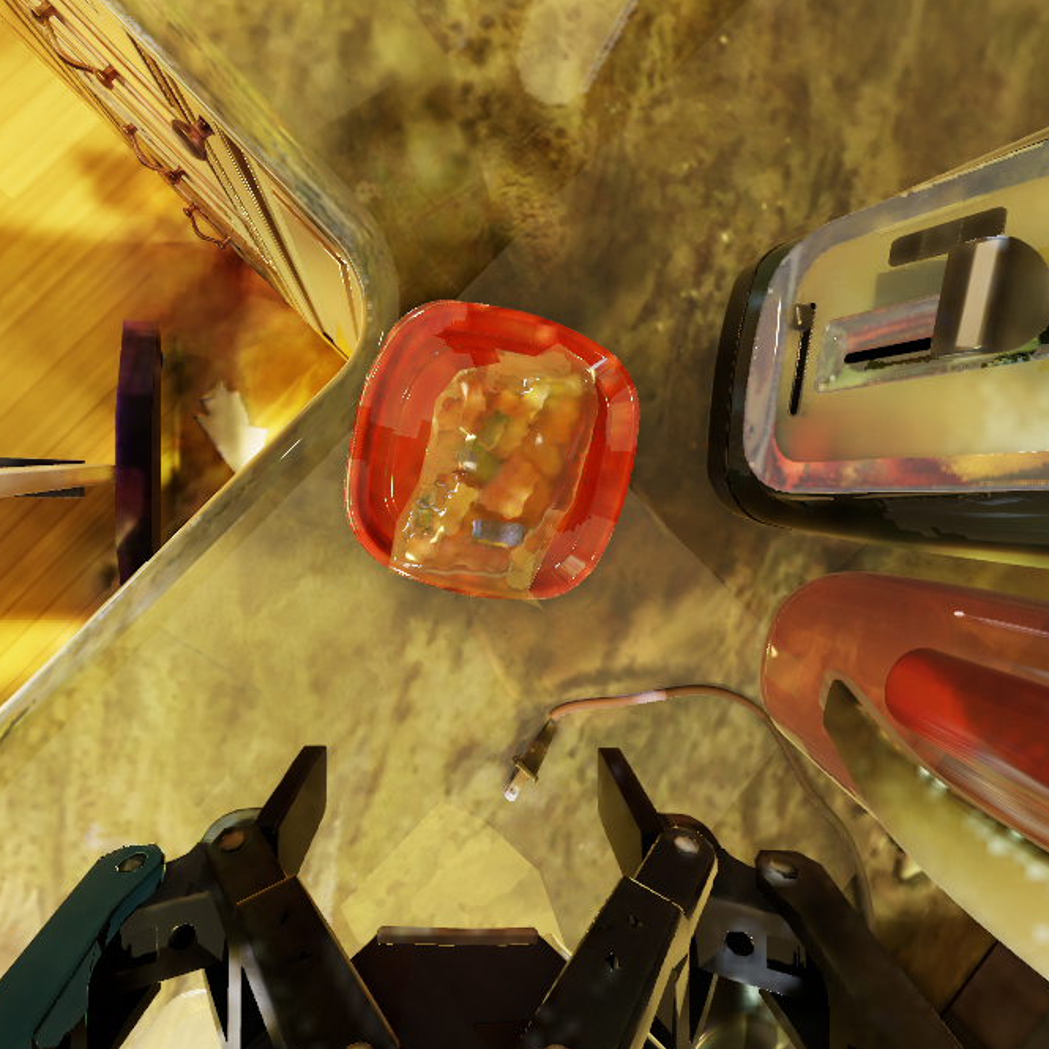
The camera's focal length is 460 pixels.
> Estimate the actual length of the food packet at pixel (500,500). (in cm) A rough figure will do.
13
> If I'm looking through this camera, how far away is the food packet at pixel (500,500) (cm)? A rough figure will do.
23
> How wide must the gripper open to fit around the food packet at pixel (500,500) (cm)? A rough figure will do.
8
